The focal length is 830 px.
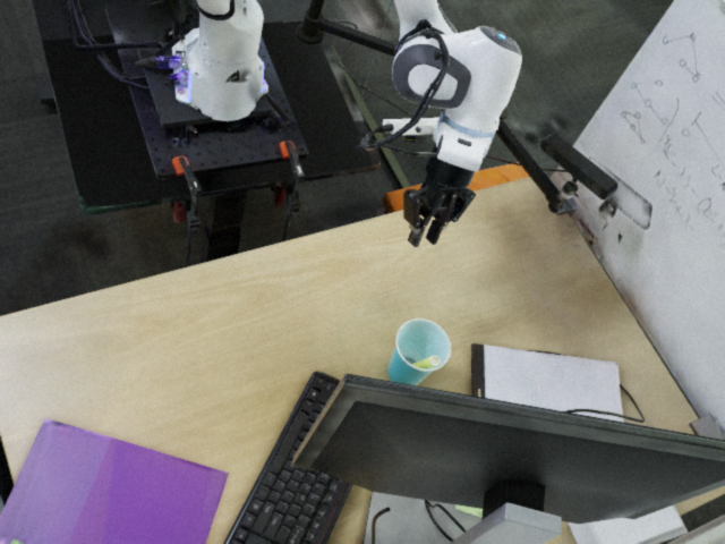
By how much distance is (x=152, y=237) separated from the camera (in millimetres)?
2355

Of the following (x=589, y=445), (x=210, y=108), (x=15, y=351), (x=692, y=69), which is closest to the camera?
(x=589, y=445)

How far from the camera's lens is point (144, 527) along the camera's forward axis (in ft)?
4.061

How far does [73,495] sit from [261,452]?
0.292 meters

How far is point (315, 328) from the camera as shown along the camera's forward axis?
1485 mm

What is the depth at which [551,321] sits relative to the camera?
5.297ft

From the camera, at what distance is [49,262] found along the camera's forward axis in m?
2.241

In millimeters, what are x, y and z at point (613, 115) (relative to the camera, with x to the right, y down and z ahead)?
(491, -307, 1622)

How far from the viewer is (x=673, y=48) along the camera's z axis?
4.755 feet

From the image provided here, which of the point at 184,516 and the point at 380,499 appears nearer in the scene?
the point at 184,516

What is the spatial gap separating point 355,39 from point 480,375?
0.803 m

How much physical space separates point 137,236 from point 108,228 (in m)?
0.084

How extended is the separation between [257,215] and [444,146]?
1.357 m

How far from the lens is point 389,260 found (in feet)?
5.241

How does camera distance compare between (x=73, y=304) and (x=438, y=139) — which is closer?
(x=438, y=139)

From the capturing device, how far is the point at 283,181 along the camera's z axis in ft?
5.355

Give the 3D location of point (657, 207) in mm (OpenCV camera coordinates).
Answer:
(564, -122, 1584)

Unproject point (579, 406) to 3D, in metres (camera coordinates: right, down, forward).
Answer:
(0.398, 0.246, 1.519)

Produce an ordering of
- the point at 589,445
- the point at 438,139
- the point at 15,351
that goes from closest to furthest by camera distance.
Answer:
the point at 589,445 < the point at 438,139 < the point at 15,351

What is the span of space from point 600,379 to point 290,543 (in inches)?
26.26

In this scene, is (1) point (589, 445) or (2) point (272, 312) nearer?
(1) point (589, 445)

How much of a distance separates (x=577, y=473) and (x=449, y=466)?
155mm

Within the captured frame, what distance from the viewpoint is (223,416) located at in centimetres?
136.2
